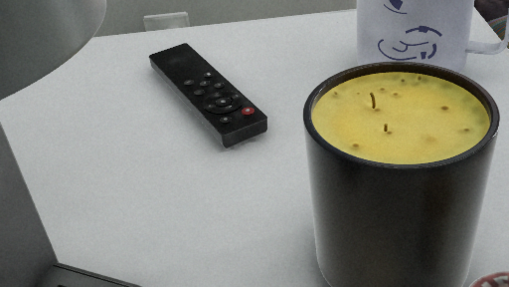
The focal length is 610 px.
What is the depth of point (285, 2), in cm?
104.6
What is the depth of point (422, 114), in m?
0.297
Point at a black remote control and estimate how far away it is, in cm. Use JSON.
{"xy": [178, 65], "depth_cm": 52.4}
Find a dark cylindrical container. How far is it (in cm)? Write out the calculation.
Location: (426, 163)
Endpoints: (308, 173), (488, 173)
Size in the image = 488 − 308 = 180 px
Actual size ≈ 8.2 cm
Depth = focal length × actual size / size in the image = 610 × 8.2 / 180 = 27.8 cm
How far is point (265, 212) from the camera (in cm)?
38.6
